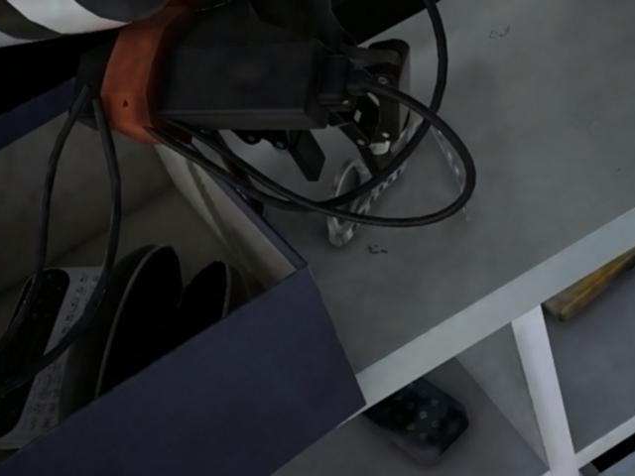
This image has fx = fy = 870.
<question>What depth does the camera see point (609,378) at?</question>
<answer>68.0 cm.</answer>
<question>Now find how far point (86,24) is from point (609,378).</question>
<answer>About 51.2 cm.</answer>
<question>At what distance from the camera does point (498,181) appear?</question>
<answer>Estimated at 57.6 cm.</answer>
